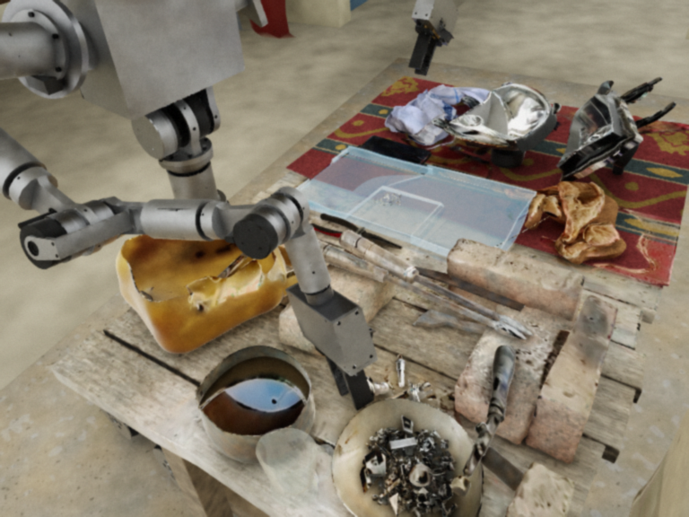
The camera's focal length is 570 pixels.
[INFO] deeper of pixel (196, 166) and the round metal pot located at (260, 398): Pixel (196, 166)
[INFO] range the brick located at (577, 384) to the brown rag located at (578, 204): 0.49 m
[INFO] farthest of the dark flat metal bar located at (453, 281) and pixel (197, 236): The dark flat metal bar located at (453, 281)
